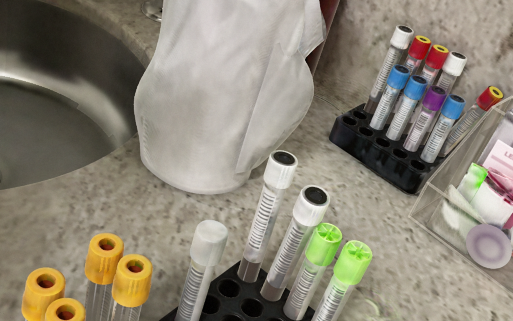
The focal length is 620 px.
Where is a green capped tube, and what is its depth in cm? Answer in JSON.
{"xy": [339, 292], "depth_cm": 32.5}
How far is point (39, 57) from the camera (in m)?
0.709
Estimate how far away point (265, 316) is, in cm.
35.2
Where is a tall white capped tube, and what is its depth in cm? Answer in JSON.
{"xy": [276, 175], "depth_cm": 32.8}
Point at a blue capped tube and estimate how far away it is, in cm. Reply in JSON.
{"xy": [390, 93], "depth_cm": 52.7}
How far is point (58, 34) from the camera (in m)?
0.688
